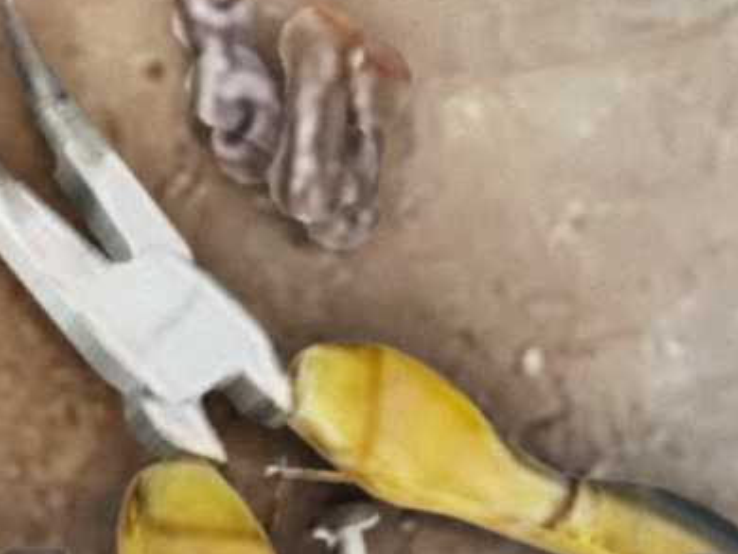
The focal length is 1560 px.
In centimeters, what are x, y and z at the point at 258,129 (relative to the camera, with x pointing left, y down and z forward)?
(1.1, -1.5, 15.6)

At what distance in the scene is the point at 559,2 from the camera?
0.544ft

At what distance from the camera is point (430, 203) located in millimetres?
164

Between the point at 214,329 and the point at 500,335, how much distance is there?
3.3cm

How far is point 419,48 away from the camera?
163 mm

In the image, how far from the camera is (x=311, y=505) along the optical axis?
0.537ft

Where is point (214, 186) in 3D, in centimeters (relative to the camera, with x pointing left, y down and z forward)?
(1.6, -0.9, 16.1)

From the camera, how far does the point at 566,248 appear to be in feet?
0.548

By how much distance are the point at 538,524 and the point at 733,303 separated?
0.114ft

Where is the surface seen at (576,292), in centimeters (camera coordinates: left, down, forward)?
(-2.2, 0.2, 16.7)

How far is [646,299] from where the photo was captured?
169 mm

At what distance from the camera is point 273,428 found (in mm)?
163

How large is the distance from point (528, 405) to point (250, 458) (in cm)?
3.0

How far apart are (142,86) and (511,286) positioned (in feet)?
0.144

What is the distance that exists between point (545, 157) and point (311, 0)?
1.16 inches

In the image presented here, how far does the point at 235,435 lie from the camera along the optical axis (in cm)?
16.2

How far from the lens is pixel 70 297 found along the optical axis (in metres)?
0.146
